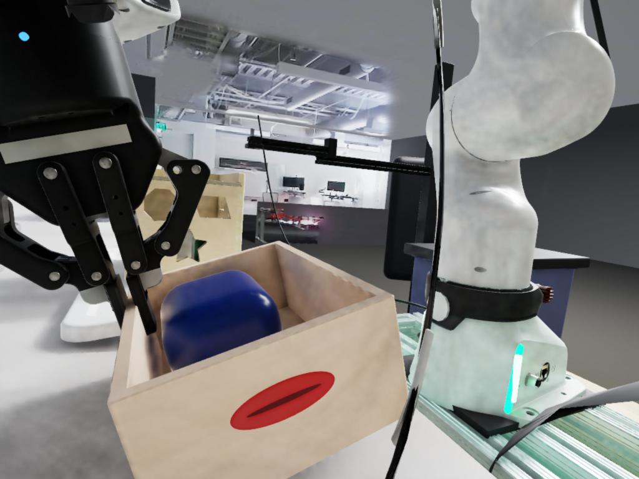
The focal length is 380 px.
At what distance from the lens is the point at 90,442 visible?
0.199m

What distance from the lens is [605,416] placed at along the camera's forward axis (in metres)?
0.431

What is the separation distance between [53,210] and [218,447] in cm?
14.2

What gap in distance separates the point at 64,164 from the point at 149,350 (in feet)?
0.361

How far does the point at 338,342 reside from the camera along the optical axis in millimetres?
158

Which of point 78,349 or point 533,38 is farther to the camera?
point 533,38

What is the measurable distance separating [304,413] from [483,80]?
347 mm

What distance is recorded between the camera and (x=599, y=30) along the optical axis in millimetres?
363

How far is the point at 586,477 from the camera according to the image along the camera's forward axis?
339 millimetres

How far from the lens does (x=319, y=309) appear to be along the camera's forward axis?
24.8 cm

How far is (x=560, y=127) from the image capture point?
32.2cm

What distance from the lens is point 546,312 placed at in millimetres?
1276

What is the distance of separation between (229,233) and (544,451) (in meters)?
0.422

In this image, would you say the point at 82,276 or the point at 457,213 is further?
the point at 457,213

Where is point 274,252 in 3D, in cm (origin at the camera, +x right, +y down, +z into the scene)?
(-3.7, 1.1, 30.8)

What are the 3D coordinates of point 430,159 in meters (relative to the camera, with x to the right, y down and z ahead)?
(0.386, -0.279, 1.313)

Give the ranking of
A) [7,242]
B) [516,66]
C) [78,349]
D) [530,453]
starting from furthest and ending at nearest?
1. [530,453]
2. [516,66]
3. [78,349]
4. [7,242]

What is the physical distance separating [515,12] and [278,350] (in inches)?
15.47

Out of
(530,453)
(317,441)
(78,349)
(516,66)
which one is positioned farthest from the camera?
(530,453)

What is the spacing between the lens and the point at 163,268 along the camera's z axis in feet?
1.524

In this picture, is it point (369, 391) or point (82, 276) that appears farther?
point (82, 276)

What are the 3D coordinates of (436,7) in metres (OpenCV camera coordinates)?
(0.087, -0.173, 0.282)

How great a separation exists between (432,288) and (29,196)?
204 mm
